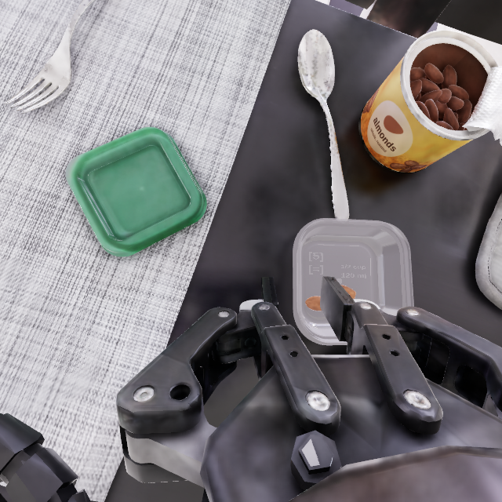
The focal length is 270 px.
Input: At what distance from the camera does the silver fork located at (60, 74) appear in m?
Output: In camera coordinates, the silver fork located at (60, 74) has a depth of 0.224m.
Input: In this image, is the silver spoon located at (315, 57) less than 0.1m from the tips of the fingers? Write 1 for yes and 0 for no.
Output: 0
Input: left or right to line up w/ the green square lid located at (128, 174)?
Output: Aligning the TCP with the green square lid located at (128, 174) requires a shift to the left.
Input: Distance of the almond located at (449, 75) from the gripper fingertips in m?
Output: The Euclidean distance from the gripper fingertips to the almond located at (449, 75) is 0.223m.
Input: How should I move — left/right, up/down — so the gripper aims at the can located at (402, 131) in m?
Output: To point right at the can located at (402, 131), I need to shift 0.089m to the right and 0.101m up.
